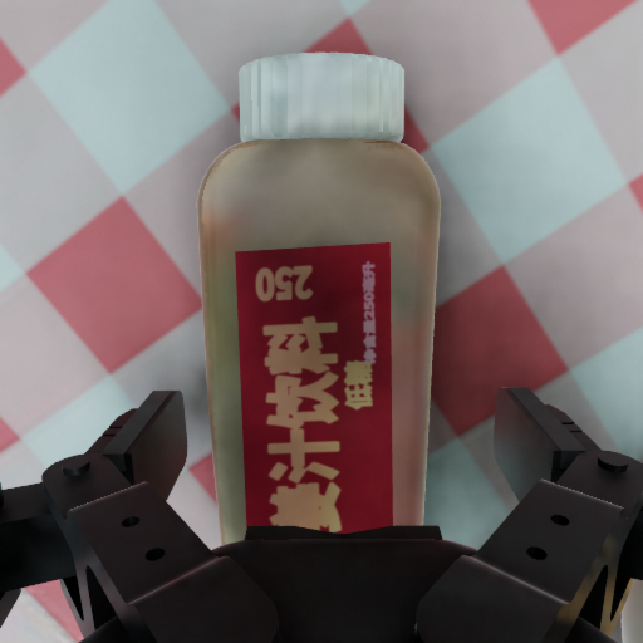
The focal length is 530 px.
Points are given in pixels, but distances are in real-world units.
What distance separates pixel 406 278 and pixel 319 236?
0.87 inches

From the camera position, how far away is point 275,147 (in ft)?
0.380

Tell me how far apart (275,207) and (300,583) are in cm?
7.7

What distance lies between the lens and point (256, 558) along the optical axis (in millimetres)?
77

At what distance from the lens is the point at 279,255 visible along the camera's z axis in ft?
0.397

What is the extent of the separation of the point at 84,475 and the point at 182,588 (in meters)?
0.047

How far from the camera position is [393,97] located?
0.118 meters

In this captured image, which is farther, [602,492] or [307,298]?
[307,298]

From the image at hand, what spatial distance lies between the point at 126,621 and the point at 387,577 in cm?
3.4

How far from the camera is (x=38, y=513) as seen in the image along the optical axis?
0.313ft

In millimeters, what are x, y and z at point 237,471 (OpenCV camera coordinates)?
(-22, 39, 137)

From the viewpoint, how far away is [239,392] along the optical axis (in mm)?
131

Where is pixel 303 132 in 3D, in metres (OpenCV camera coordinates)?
(-0.004, -0.040, 0.112)

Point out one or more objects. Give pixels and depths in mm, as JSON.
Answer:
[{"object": "light brown bottle", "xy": [332, 298], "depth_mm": 123}]

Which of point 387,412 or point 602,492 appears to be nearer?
point 602,492

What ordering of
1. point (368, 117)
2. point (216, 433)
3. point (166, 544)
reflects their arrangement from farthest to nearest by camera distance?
point (216, 433) → point (368, 117) → point (166, 544)

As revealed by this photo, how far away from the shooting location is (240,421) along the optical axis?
13.3cm

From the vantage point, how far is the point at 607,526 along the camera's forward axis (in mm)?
73
